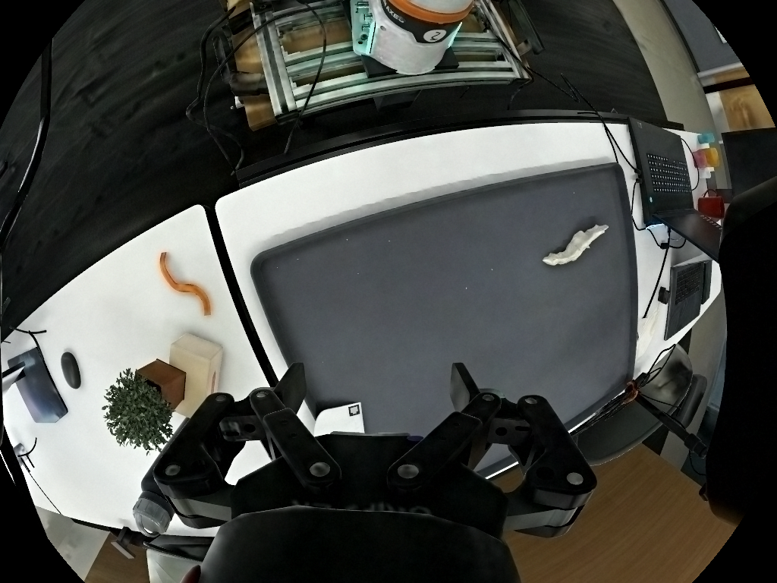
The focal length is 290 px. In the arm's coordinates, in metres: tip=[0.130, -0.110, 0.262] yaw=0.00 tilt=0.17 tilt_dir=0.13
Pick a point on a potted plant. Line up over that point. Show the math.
Potted plant: pixel (159, 401)
Where the gripper would land: (352, 289)
Gap right in the image: about -0.272 m
Gap up in the image: about -0.116 m
Image right, in the arm's axes = (cos(yaw), sin(yaw)) = (cos(0.00), sin(0.00)) = (1.000, 0.000)
Image up, in the arm's axes = (-sin(yaw), cos(yaw)) = (0.000, 1.000)
Move = gap right * image right + gap up * image up = -0.272 * (1.000, 0.000) + (-0.116) * (0.000, 1.000) = (-0.272, -0.116) m
Target = tip + move = (0.130, -0.110) + (-0.272, -0.116) = (-0.142, -0.226) m
Length of the move = sqrt((-0.272)^2 + (-0.116)^2) = 0.296 m
Lined up to begin with (within 0.02 m)? 0.296 >= 0.02, so no
